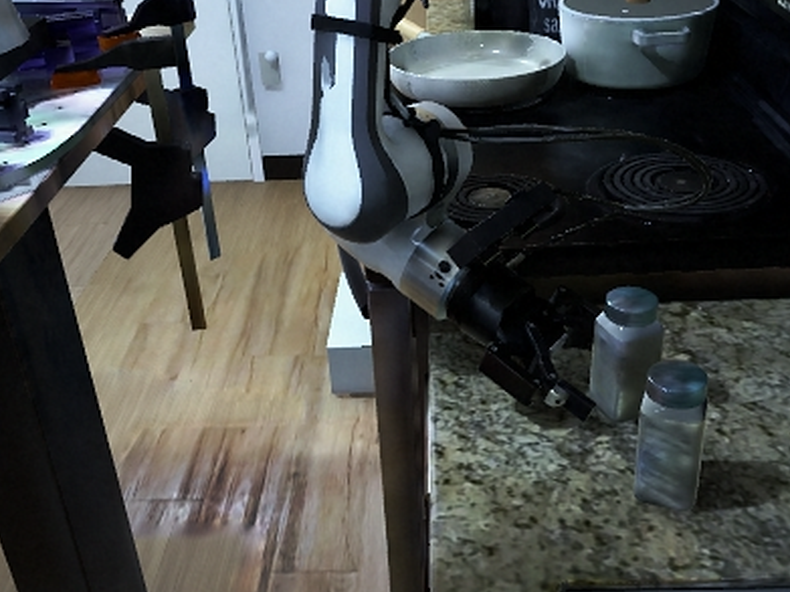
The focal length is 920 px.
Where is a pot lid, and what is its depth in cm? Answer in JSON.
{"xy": [605, 1], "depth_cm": 148.0}
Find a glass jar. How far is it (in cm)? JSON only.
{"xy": [673, 471], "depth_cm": 71.6}
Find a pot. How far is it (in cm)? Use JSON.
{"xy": [629, 67], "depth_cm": 140.2}
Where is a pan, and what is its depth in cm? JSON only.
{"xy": [540, 65], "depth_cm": 154.0}
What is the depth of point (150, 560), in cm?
187.1
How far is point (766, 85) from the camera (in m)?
1.352
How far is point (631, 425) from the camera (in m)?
0.833
